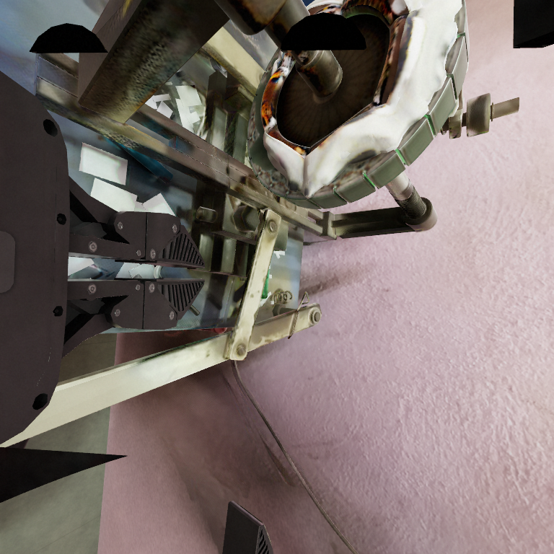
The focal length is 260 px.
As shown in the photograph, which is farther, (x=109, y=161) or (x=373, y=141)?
(x=109, y=161)

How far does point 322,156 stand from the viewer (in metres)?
0.099

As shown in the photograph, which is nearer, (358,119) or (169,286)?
(358,119)

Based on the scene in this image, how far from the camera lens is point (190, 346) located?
0.193 metres

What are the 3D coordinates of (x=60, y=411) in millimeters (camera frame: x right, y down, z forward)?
(-117, 73, 143)

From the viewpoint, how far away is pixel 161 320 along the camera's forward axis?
147mm

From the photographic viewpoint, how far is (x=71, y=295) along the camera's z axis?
0.089 meters

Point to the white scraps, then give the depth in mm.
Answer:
(190,95), 224 mm

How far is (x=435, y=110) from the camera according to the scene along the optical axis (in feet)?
0.285

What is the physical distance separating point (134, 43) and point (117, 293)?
9.2 centimetres

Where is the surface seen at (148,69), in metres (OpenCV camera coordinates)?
(-0.050, -0.081, 0.102)

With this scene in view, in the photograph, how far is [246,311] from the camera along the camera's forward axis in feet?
0.719

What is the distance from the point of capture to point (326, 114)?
11.3 centimetres

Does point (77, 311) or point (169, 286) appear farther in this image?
point (169, 286)

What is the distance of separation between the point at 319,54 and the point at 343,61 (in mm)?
21

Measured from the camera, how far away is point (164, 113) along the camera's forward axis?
0.680 ft

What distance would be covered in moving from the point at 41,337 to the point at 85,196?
2.25 inches
